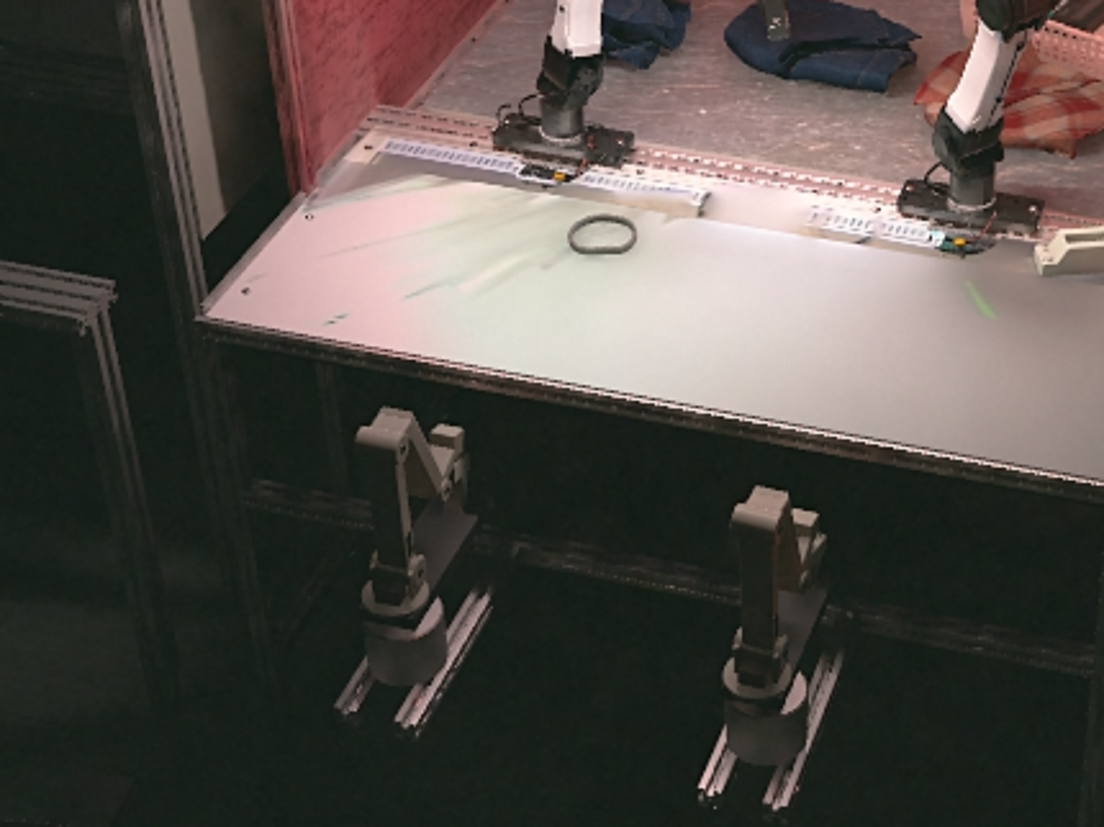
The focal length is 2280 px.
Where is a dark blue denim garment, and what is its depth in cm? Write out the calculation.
Pixel: (848, 62)
Edge pixels: (724, 29), (918, 55)
Size in pixels = sqrt((918 - 724)^2 + (55 - 29)^2) = 196 px
Physical size ≈ 30.6 cm
Depth = focal length * physical size / size in pixels = 2280 * 30.6 / 196 = 356.0 cm
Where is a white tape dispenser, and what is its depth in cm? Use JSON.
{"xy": [1079, 245], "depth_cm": 305.0}
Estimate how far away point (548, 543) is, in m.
3.052
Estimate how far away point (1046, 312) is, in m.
2.995
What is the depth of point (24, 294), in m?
3.026
